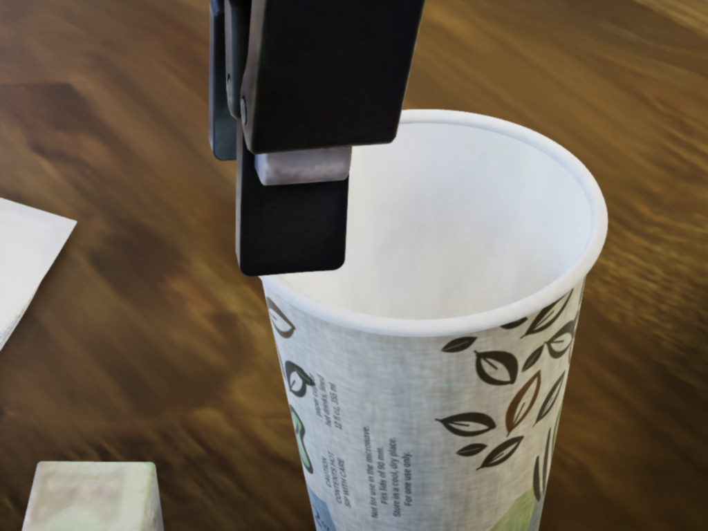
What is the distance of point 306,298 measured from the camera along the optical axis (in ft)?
1.518

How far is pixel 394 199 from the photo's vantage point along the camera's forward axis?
1.746 feet

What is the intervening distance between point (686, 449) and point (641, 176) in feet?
0.439

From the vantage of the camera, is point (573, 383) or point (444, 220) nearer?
point (444, 220)

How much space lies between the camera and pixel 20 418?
0.605m

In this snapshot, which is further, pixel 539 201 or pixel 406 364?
pixel 539 201

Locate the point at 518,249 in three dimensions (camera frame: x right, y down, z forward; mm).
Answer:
(43, -4, 529)

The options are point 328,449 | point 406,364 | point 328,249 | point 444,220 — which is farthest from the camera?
point 444,220

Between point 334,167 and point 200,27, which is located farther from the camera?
point 200,27

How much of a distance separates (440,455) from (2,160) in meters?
0.277

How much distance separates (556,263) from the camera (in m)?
0.518

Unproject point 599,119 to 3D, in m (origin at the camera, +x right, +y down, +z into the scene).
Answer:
(0.087, -0.051, 0.716)

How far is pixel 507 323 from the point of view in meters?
0.463

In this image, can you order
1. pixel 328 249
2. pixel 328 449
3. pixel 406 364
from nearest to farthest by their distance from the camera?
pixel 328 249 < pixel 406 364 < pixel 328 449

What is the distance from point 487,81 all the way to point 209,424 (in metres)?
0.201

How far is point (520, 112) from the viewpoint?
72.2 cm

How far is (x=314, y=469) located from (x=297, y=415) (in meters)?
0.017

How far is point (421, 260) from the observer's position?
54.3cm

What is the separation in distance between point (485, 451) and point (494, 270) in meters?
0.064

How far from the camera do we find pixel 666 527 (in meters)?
0.560

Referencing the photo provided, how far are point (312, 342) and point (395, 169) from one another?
0.071 metres

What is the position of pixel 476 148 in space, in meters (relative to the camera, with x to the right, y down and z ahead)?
(0.032, -0.030, 0.521)

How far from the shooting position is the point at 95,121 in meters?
0.728
